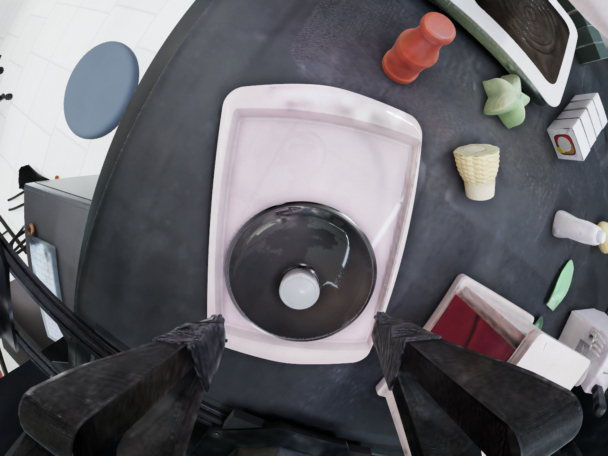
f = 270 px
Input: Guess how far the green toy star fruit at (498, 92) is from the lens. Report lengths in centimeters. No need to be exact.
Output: That's 16cm.
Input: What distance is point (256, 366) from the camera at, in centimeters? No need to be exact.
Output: 24cm from the camera.
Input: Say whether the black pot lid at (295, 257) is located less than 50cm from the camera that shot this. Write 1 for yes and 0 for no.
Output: 1
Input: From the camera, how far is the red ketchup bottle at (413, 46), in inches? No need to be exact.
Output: That's 5in.
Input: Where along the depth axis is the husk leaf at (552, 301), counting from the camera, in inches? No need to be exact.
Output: Looks like 9in.
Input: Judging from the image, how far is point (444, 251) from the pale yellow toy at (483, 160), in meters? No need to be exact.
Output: My estimate is 0.09m.
